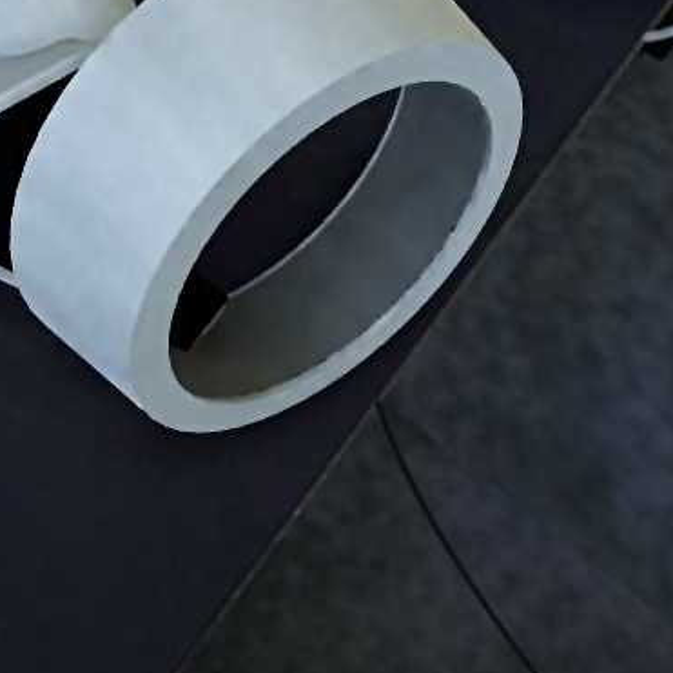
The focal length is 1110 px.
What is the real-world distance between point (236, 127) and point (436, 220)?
0.238 ft

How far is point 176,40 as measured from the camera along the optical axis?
0.15 metres

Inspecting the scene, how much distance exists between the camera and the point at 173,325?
0.678 ft

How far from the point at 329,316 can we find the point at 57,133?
0.08 meters

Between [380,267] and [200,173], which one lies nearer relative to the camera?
[200,173]

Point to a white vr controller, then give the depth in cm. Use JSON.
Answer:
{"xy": [86, 86], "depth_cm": 15.5}

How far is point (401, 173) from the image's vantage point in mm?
219

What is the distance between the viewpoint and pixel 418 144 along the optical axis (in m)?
0.21

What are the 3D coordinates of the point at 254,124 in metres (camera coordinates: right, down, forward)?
(-0.011, -0.029, 0.148)

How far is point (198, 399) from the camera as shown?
18.8 centimetres

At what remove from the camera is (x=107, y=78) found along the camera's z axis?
15.3cm

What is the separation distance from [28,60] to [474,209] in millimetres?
86

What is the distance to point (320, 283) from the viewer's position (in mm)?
224

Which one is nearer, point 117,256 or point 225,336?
point 117,256

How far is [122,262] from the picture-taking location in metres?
0.16

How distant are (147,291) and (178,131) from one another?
0.076 feet

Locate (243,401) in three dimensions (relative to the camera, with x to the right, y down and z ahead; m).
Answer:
(-0.017, 0.012, 0.199)
